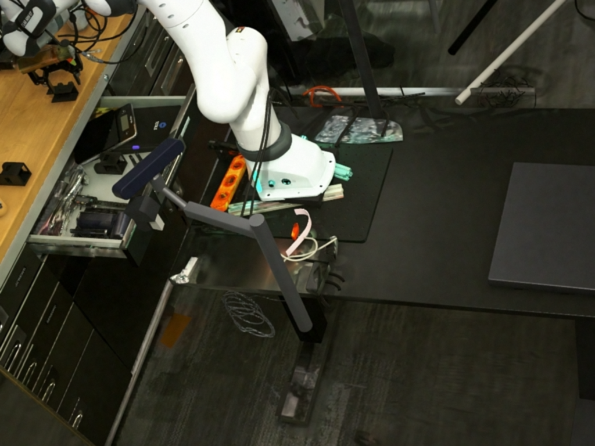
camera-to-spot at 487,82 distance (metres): 3.55
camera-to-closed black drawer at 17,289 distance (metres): 2.37
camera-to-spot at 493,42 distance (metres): 3.68
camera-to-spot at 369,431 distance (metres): 2.77
